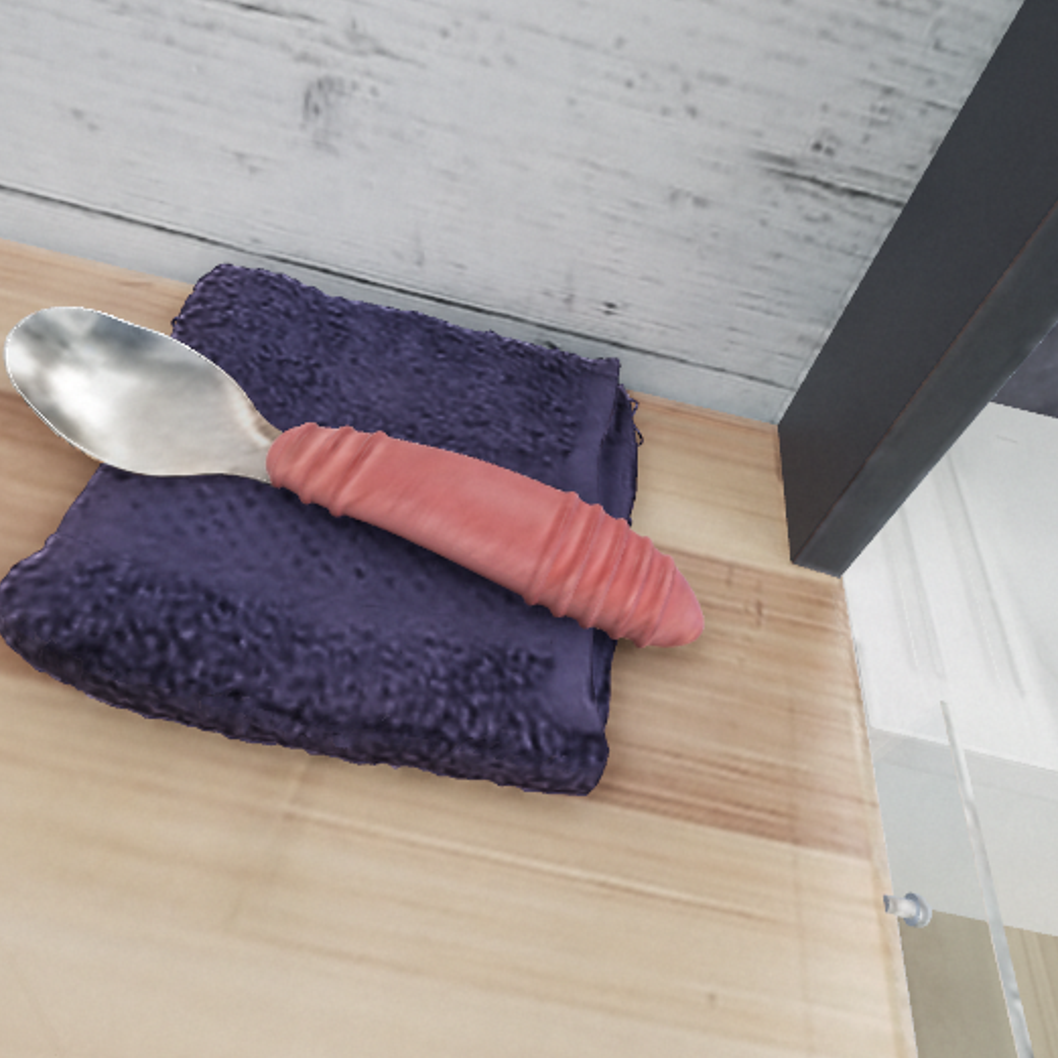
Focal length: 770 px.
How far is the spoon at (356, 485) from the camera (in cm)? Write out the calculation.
Physical size ≈ 13.6 cm
Edge pixels: (4, 349), (702, 618)
Size in the image = √((702 − 4)² + (618 − 349)²) = 748 px
Distance = focal length × physical size / size in the image = 770 × 13.6 / 748 = 14.0 cm
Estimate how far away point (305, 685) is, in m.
0.122
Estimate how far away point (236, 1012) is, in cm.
10.5
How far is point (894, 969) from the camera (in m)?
0.124
